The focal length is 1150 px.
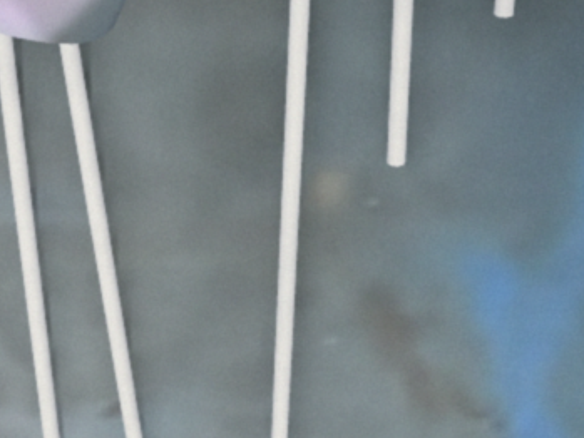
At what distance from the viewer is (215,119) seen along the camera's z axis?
15.6cm

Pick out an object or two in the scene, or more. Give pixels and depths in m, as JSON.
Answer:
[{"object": "long white tube", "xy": [286, 226], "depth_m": 0.161}]

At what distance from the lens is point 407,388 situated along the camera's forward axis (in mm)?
179

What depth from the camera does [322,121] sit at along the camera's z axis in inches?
6.18

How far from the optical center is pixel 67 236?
16.4 centimetres

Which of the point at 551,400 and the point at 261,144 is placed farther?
the point at 551,400

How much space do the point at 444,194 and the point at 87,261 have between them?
0.05 meters

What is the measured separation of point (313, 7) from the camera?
0.15 metres

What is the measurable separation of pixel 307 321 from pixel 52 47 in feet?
0.18

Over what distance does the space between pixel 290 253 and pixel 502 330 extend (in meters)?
0.04

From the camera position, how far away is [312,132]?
158mm

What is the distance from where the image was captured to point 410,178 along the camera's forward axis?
16.1 cm

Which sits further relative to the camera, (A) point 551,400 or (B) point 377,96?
(A) point 551,400

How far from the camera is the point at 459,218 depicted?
6.48 inches

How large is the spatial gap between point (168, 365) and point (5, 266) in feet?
0.10

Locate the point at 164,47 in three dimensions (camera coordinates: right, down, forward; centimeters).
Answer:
(-1.7, -2.3, 15.1)

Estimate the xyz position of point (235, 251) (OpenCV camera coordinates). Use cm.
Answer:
(-0.8, 0.5, 16.6)
